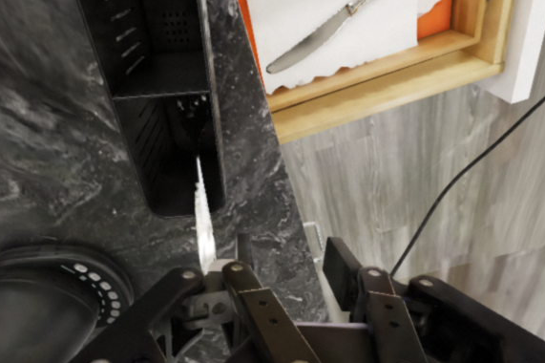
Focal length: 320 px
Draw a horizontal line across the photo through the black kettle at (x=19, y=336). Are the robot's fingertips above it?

Yes

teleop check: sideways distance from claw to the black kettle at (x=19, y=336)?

Left 26.4 centimetres

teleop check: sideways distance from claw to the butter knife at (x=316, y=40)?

Right 7.2 centimetres

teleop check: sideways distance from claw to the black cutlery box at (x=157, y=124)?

Left 9.6 centimetres

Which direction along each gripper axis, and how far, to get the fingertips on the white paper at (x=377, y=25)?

Right 14.5 centimetres, up 16.1 centimetres, forward 29.0 centimetres

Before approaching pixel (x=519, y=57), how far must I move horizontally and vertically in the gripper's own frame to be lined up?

Right 27.7 centimetres, up 11.9 centimetres

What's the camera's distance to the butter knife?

39.2 centimetres

